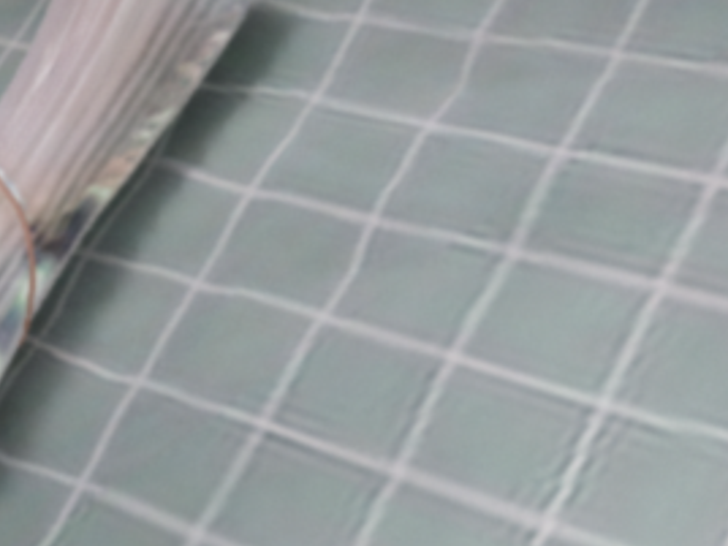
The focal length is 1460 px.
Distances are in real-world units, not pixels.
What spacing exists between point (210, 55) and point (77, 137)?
0.059m

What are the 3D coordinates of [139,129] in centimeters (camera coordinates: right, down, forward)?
(-7.5, -4.8, 48.9)

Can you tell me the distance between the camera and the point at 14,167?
470mm

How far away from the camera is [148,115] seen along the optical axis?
0.491 metres

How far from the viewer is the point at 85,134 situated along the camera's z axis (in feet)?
1.567

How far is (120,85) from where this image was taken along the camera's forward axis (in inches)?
19.06

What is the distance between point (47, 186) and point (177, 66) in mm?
63

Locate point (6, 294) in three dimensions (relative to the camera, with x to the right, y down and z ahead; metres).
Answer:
(-0.113, 0.007, 0.457)

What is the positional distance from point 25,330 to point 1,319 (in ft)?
0.054

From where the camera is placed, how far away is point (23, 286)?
0.462 m

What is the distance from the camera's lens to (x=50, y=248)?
46.8 cm

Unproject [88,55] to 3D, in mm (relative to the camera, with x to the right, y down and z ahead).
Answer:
(-92, -72, 485)

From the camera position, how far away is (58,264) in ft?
1.557

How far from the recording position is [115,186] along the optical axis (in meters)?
0.489

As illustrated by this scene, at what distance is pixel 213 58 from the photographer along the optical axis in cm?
51.2
